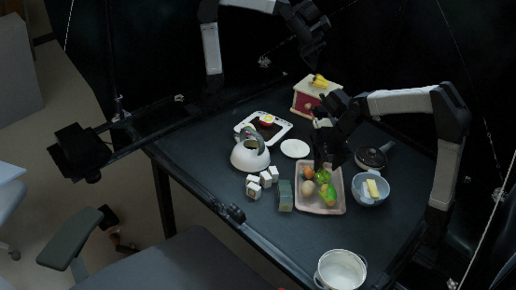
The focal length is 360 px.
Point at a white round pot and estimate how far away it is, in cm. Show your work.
Position in the image: (352, 269)
Opposite edges: (317, 265), (362, 282)
Apparent span = √((362 - 317)² + (282 - 265)²) = 48 px
Physical span ≈ 11.4 cm
Distance = focal length · physical span / apparent span = 360 · 11.4 / 48 = 85.5 cm
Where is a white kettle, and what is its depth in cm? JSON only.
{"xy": [251, 161], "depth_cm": 106.6}
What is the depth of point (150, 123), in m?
1.21
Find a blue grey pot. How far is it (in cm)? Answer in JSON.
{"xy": [381, 181], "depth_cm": 110.1}
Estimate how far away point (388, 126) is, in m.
1.40
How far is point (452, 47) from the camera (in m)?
1.08
